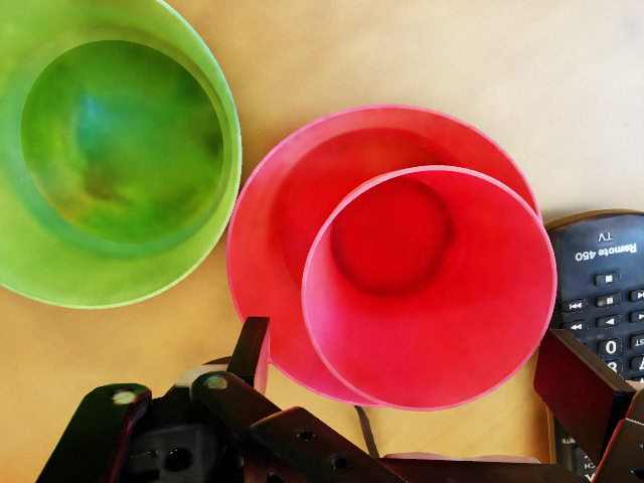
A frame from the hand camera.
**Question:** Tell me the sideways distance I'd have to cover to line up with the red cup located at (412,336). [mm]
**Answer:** Probably 10 mm to the right.

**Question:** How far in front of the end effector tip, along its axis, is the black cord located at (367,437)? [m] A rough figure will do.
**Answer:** 0.06 m more.

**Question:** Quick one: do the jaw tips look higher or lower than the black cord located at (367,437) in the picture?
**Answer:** In the picture, the jaw tips appear higher than the black cord located at (367,437).

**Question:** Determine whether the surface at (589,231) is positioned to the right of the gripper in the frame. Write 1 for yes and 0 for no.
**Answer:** 1

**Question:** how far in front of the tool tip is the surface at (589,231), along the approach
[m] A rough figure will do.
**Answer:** Looks like 0.05 m.

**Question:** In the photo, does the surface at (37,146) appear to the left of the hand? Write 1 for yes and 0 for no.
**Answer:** 1

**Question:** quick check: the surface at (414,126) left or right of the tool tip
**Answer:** Right!

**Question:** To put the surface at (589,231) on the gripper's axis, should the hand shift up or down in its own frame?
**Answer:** Go up.

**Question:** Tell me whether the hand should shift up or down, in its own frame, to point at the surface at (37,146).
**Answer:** You'd move up.

